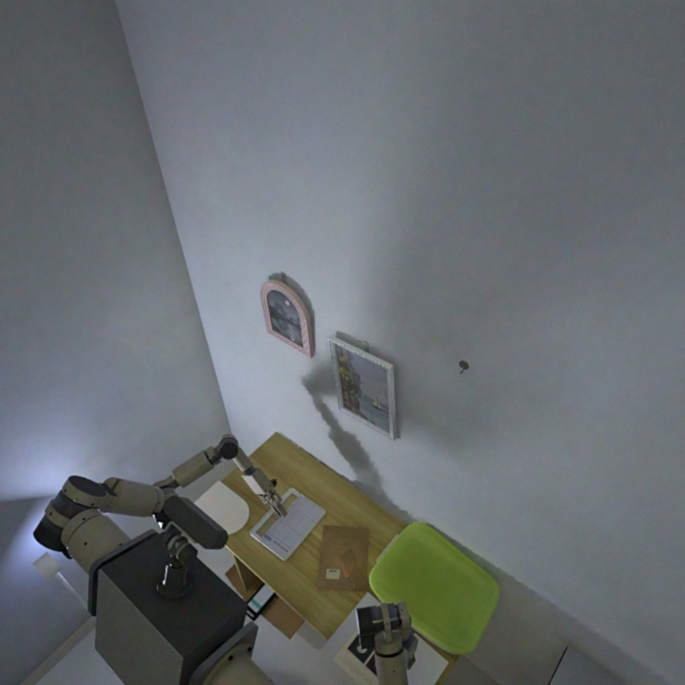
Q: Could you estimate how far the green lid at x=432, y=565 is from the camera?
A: 5.4 ft.
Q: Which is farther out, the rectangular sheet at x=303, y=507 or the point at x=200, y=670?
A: The rectangular sheet at x=303, y=507.
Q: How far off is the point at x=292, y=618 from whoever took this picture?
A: 7.2 ft.
